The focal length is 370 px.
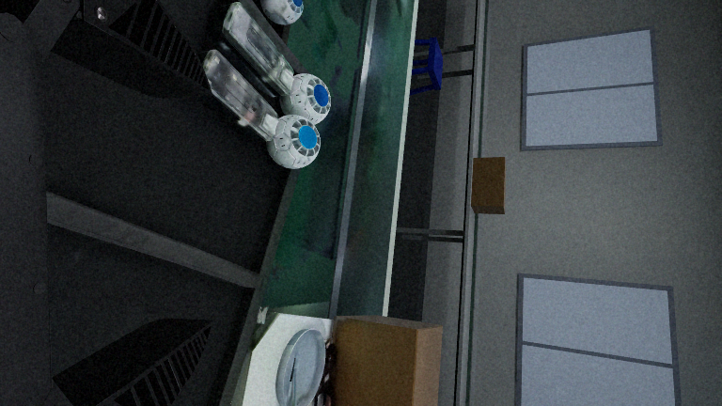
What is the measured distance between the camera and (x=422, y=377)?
0.572 metres

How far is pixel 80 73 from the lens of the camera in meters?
0.264

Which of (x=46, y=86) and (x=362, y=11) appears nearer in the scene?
(x=46, y=86)

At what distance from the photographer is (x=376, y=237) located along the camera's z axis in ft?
3.327

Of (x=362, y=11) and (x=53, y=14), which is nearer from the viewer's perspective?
(x=53, y=14)

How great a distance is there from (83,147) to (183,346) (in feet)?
0.698

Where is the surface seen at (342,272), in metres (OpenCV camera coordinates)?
(-0.041, 0.156, 0.825)

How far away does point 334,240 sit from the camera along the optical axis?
0.786m

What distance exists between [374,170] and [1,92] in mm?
936

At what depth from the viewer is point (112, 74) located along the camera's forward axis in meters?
0.130

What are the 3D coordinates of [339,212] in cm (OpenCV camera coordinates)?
(-4.7, 2.2, 80.8)

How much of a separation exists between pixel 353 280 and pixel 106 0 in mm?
815

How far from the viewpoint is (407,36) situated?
1.246 meters

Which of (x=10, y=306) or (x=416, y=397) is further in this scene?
(x=416, y=397)

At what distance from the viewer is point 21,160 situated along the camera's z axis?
67mm

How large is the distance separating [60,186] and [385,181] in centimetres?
87.0

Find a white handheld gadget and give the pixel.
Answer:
[288, 140]

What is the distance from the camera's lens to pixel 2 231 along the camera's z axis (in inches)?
2.51
